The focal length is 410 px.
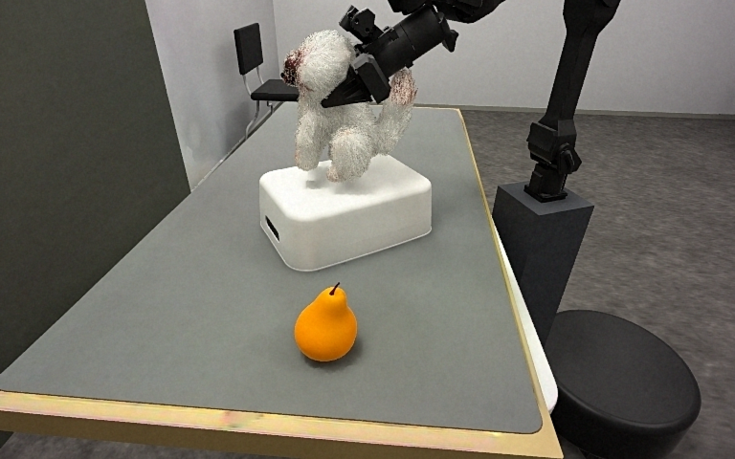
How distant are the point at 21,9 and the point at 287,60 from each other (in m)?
1.099

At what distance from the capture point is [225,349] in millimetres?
505

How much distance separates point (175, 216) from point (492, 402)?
63.6cm

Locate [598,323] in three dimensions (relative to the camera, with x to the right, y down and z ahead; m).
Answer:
(0.751, 0.306, 1.323)

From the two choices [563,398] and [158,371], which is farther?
[563,398]

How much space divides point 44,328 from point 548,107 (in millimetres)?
1565

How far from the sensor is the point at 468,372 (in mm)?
481

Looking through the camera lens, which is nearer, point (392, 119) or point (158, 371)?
point (158, 371)

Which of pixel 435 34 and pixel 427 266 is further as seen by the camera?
pixel 427 266

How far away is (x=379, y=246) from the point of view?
0.683 m

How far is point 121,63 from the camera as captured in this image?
158.8 cm

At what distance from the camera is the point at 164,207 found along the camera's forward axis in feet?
6.375

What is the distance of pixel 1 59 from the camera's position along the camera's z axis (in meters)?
1.108

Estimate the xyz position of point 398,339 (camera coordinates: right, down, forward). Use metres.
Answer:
(0.040, 0.142, 0.522)

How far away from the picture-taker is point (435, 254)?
682 millimetres

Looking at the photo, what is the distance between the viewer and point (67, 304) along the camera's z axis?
4.537 feet

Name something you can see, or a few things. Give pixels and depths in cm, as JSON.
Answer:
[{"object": "white plush toy", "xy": [361, 134], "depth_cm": 62.0}, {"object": "orange pear", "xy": [336, 325], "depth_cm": 46.1}]

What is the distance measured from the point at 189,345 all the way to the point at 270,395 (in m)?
0.134
